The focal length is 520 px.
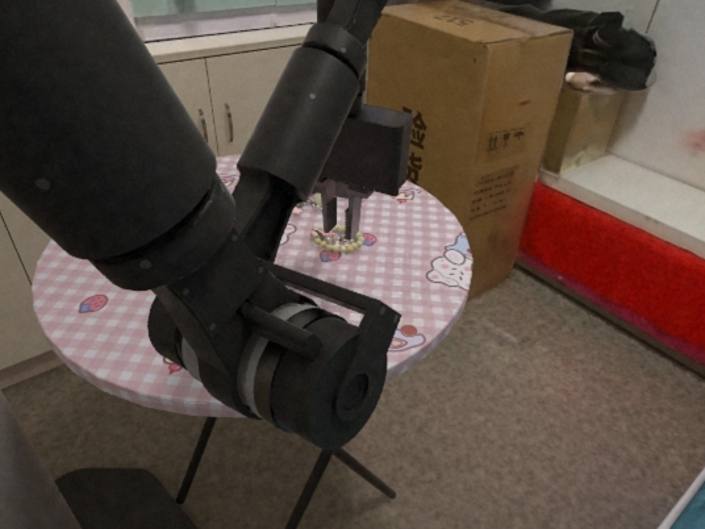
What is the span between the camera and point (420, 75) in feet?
4.612

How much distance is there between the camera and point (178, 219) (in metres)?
0.228

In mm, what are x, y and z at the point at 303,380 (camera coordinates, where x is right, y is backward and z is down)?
(-27, -286, 64)

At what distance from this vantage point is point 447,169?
1.439 metres

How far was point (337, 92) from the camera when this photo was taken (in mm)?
398

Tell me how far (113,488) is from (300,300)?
1.057 m

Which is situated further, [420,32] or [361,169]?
[420,32]

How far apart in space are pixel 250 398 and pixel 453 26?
49.75 inches

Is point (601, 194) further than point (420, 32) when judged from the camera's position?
Yes

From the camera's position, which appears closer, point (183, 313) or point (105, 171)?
point (105, 171)

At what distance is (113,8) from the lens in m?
0.198

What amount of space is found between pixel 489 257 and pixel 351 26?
134.5cm

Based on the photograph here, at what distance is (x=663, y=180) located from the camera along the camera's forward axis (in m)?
1.659

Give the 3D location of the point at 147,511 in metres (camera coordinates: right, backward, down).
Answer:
(-0.432, -1.116, 0.522)

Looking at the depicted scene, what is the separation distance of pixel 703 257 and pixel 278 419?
146.3cm

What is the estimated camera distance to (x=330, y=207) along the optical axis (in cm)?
61.6

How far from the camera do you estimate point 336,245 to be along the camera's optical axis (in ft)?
2.409
